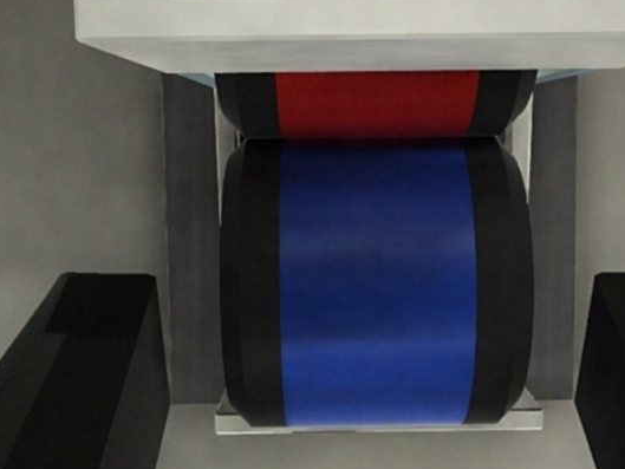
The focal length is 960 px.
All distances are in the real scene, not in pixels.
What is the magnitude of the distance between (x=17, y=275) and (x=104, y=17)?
10.8 centimetres

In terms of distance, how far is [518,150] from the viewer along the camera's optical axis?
0.449ft

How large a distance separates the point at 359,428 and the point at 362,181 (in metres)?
0.038

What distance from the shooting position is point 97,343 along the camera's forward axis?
0.343 feet

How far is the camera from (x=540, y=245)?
5.88 inches

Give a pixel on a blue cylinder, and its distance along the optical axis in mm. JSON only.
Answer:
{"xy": [325, 316], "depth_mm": 108}

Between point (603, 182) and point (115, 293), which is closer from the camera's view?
point (115, 293)

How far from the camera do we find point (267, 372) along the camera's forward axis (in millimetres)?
110

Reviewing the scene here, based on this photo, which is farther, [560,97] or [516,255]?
[560,97]

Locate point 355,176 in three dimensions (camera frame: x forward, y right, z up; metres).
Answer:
(0.112, 0.005, 0.007)

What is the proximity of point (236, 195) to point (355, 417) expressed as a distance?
0.101 ft

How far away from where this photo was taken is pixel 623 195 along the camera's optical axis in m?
0.158

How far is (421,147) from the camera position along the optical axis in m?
0.117

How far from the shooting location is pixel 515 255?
10.7 centimetres

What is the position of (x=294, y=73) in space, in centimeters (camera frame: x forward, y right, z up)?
(10.4, -0.2, 1.7)

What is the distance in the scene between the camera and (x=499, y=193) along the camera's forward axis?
0.362 ft
